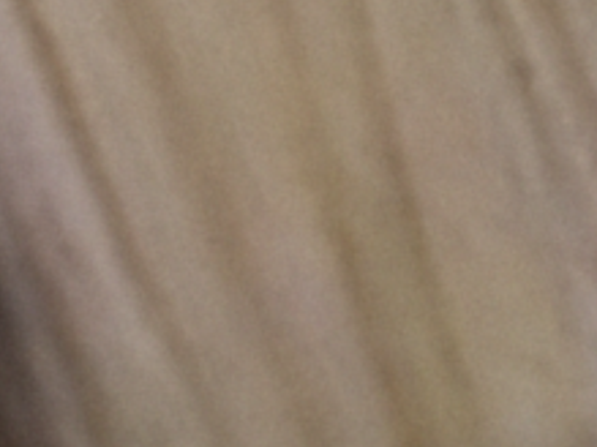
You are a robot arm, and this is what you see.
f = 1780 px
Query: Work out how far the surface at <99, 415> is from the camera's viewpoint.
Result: About 18.1 cm from the camera.
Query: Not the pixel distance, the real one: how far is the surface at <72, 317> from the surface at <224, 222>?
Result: Best guess: 1.9 cm.
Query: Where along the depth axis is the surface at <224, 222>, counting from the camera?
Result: 19.0 cm, roughly.
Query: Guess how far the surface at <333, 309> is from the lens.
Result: Roughly 18.9 cm from the viewpoint.
